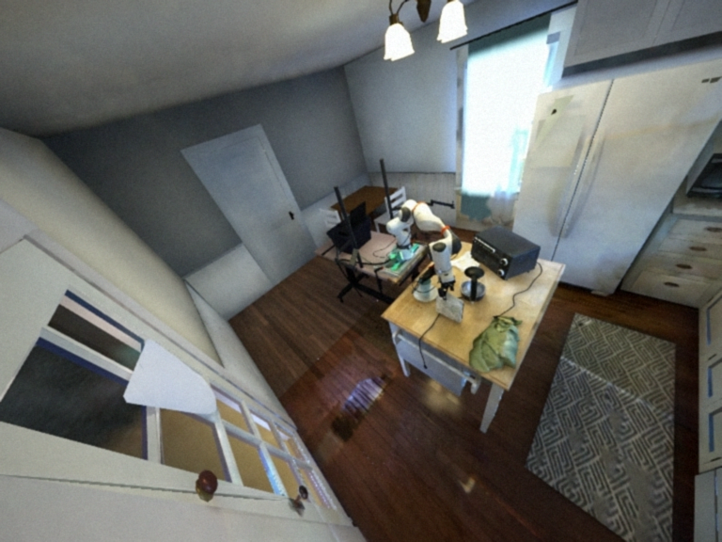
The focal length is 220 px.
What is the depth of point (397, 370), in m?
2.153
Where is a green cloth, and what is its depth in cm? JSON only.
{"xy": [493, 352], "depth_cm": 113.9}
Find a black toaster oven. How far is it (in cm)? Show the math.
Position in the image: (498, 243)
Edges: (493, 272), (514, 233)
Size in the image = sqrt((514 - 493)^2 + (272 - 233)^2) = 44 px
True size ≈ 30.4 cm
Distance = focal length * true size / size in the image = 220 * 30.4 / 44 = 152.0 cm
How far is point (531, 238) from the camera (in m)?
2.283
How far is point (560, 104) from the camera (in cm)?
161.1
